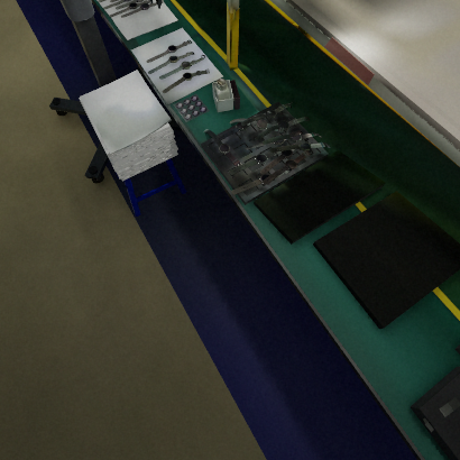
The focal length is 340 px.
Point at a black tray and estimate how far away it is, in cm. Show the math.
Location: (320, 187)
Opposite edges: (305, 170), (334, 216)
Size in pixels = sqrt((334 - 305)^2 + (216 - 170)^2) = 54 px
True size ≈ 21.9 cm
Depth = focal length * true size / size in pixels = 340 * 21.9 / 54 = 137.9 cm
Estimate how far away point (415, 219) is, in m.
1.253
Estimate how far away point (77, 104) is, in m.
2.413
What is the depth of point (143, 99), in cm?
168.2
